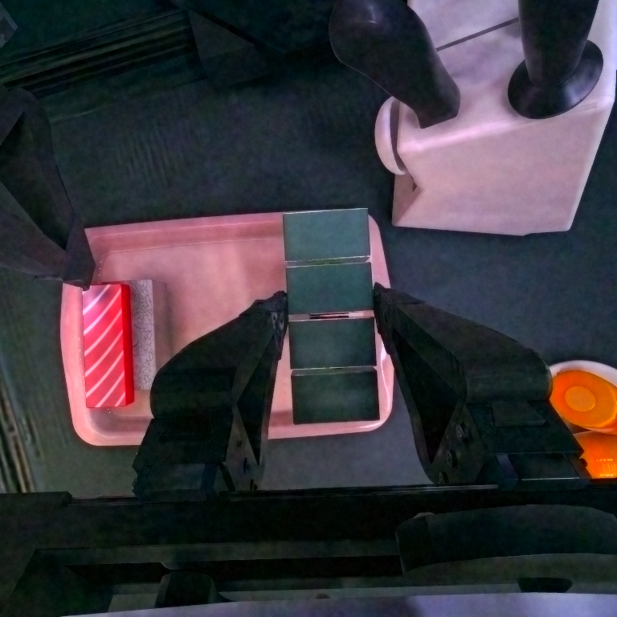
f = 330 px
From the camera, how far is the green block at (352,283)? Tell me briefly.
Maybe 5.4 inches.
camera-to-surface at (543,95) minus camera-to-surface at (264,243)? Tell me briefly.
Approximately -5.3 inches.
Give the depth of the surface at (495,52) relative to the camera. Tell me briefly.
Around 4.4 inches.
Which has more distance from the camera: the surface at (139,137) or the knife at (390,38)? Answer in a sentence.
The surface at (139,137) is farther.
